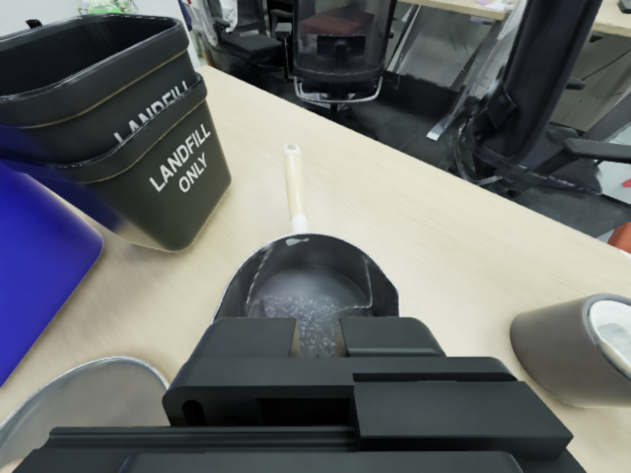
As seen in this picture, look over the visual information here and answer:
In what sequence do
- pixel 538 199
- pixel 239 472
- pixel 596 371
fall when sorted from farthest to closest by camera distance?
pixel 538 199 > pixel 596 371 > pixel 239 472

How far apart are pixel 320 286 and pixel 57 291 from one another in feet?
1.03

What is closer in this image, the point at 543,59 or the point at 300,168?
the point at 300,168

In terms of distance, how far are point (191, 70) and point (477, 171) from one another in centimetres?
129.8

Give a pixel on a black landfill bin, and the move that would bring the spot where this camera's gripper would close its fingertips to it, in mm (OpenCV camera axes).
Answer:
(61,63), offset (-259, -256, 73)

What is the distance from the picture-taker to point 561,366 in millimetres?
203

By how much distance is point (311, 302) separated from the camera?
0.891 ft

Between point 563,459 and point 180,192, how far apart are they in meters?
0.32

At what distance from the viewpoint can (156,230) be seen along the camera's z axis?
9.90 inches

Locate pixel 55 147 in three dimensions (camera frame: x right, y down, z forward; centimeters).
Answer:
(-18.9, -6.5, 15.8)

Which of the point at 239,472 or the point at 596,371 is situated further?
the point at 596,371

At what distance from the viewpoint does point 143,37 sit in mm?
247

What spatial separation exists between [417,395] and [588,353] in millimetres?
272

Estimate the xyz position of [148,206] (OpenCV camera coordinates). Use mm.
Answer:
(-174, -31, 226)

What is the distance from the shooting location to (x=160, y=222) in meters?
0.25

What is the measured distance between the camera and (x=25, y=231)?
0.22 metres

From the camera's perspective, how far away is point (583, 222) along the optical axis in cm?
131.0

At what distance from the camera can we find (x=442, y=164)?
1.60 metres
